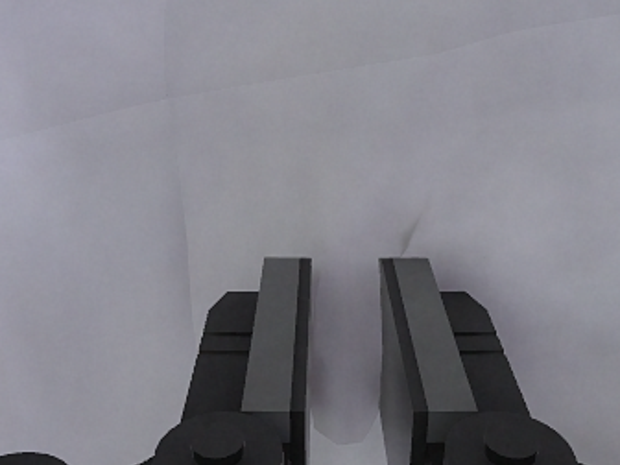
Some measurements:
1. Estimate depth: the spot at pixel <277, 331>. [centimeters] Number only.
9.6
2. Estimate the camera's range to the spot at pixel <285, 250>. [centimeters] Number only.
13.0
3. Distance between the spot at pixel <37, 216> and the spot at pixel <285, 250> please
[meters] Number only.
0.077
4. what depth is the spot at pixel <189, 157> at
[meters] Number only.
0.158
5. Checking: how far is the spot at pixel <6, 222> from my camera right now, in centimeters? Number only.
18.7
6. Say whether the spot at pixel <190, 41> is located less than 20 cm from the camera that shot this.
Yep
